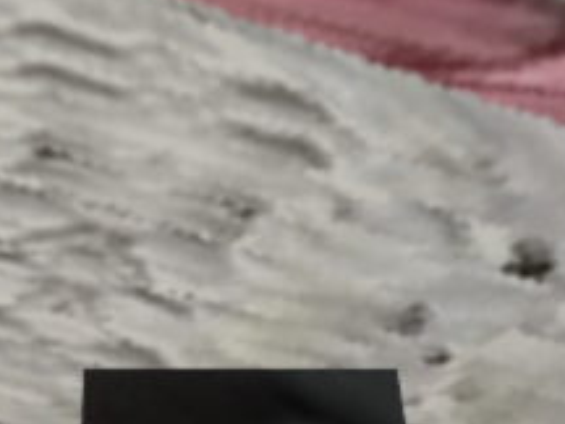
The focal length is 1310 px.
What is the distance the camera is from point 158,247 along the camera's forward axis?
0.452 feet

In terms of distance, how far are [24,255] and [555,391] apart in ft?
0.206

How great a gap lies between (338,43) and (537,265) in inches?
1.40

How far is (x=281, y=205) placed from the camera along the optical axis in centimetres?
13.5

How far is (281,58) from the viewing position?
4.87 inches

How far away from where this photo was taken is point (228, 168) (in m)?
0.132

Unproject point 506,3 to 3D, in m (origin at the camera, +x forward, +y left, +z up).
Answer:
(0.121, -0.020, 0.019)

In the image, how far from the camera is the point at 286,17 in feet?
0.397

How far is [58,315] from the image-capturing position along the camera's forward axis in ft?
0.470

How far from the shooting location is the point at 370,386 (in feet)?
0.302

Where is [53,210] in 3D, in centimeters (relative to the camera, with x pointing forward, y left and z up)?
(13.4, 2.4, 0.0)

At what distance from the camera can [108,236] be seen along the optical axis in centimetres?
13.6

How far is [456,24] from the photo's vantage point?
0.122 m

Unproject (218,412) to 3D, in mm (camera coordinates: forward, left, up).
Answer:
(89, 4, -14)
